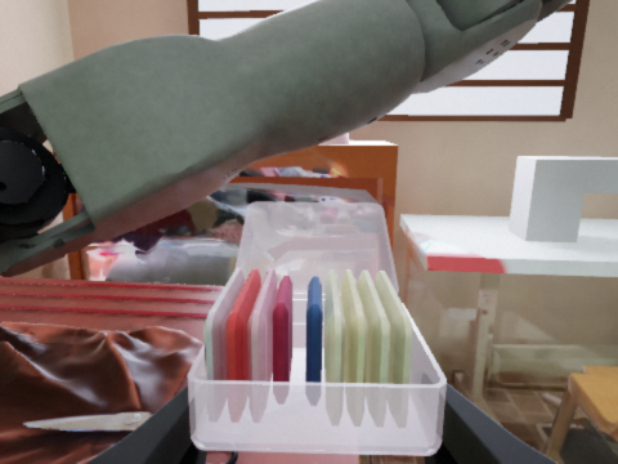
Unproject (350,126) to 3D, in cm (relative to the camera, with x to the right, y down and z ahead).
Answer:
(3.3, -8.3, 33.9)

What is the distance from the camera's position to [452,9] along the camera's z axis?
0.377 metres

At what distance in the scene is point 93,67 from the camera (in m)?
0.243

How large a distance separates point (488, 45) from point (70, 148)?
13.80 inches

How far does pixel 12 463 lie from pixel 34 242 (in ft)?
0.740

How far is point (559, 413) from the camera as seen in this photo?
4.221 feet

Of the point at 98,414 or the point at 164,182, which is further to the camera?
the point at 98,414

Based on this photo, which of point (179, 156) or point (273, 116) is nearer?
point (179, 156)

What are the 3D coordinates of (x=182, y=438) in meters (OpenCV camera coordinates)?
(-0.026, 0.043, 0.088)

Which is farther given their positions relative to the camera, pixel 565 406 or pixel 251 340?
pixel 565 406

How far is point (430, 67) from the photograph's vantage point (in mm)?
361

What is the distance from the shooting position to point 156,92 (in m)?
0.250

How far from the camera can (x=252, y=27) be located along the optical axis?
298 millimetres

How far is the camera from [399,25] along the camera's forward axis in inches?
12.60

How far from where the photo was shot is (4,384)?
43.2 centimetres

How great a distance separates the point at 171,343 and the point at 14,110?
35.3 centimetres

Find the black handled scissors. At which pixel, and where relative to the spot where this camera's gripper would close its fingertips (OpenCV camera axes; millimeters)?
(95,423), offset (-190, 127, 262)

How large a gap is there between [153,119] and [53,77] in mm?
59
